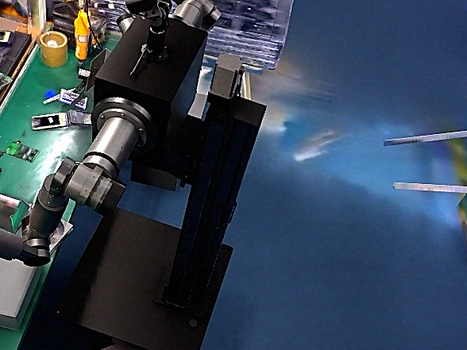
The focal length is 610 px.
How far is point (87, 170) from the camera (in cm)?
124.4
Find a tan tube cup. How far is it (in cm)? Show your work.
Location: (52, 55)
Edges: (54, 31), (54, 66)
Apparent span = 66 - 31 = 35 px
Real span ≈ 12.3 cm
Depth = focal length × real span / apparent span = 610 × 12.3 / 35 = 214.4 cm
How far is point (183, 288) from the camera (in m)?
2.075
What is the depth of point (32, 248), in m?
1.437
